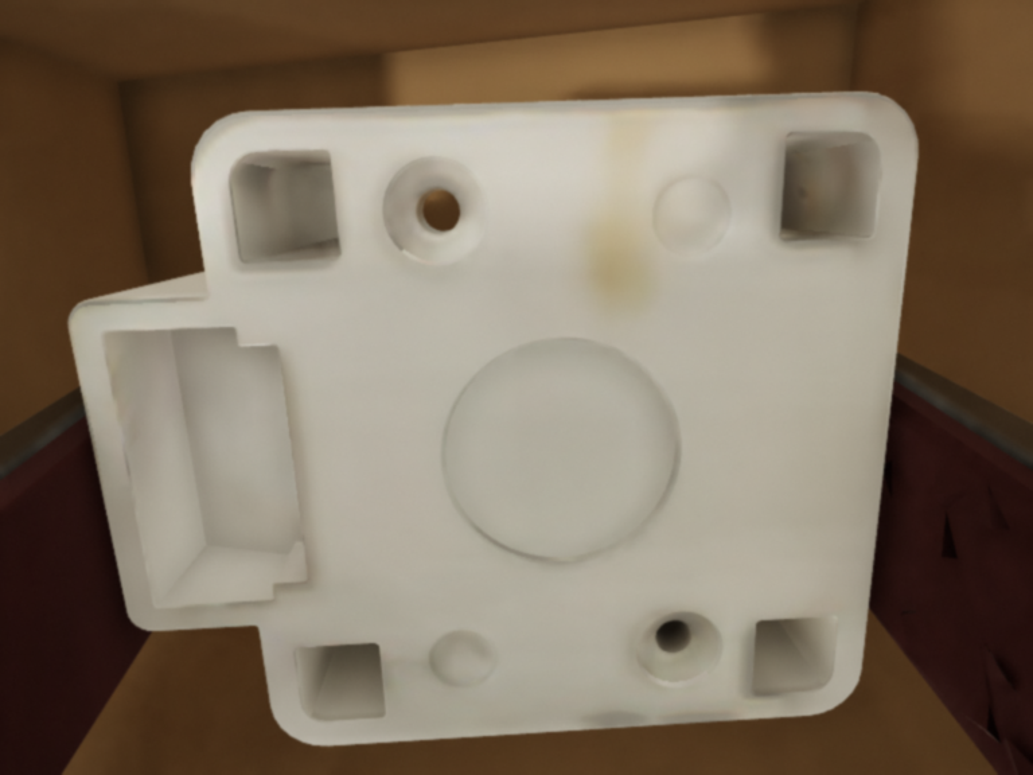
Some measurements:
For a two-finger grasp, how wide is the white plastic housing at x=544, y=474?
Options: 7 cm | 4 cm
7 cm
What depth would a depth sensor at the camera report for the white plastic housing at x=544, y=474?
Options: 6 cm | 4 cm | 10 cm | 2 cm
6 cm
